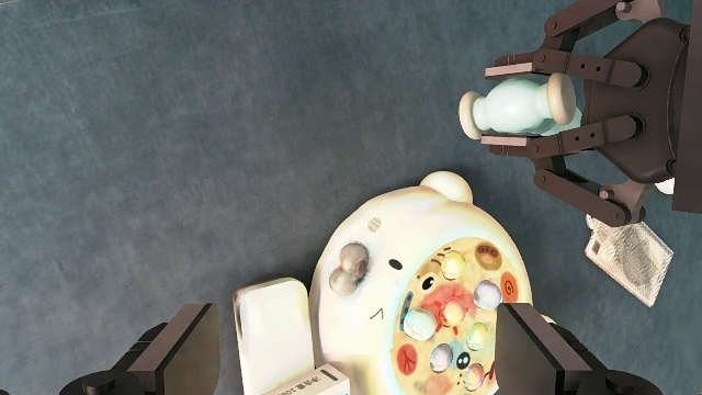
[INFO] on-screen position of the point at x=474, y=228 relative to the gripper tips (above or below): above
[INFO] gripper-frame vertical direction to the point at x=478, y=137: up
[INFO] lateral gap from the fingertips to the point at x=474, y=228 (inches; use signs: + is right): 3.9
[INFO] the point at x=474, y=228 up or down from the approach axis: down
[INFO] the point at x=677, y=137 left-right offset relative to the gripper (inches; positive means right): 5.7
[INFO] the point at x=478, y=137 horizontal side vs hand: right
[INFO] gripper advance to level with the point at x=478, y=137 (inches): 9.5
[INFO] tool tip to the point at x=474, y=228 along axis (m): 0.286
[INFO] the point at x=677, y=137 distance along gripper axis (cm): 11.1
